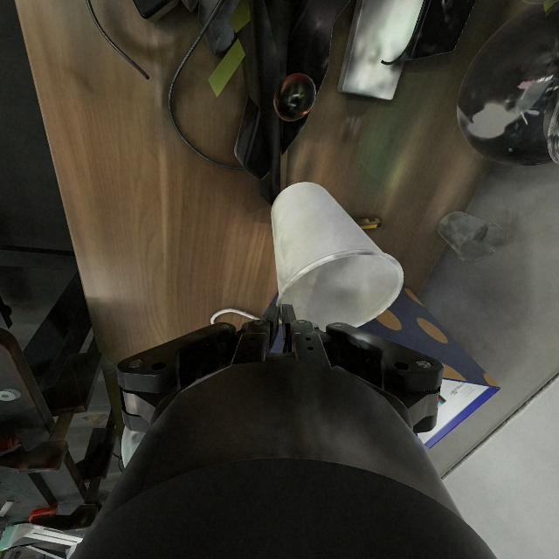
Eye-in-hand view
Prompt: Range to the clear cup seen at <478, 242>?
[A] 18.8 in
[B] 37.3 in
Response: [A]

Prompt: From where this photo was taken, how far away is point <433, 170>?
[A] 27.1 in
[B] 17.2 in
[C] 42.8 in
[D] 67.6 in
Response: [B]

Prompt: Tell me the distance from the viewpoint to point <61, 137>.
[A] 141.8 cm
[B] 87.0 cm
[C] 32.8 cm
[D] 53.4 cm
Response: [C]

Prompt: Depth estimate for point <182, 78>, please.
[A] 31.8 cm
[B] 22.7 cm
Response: [A]

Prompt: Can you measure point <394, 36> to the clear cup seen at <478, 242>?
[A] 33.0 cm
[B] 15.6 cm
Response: [A]

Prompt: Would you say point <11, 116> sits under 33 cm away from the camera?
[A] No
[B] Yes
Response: [A]

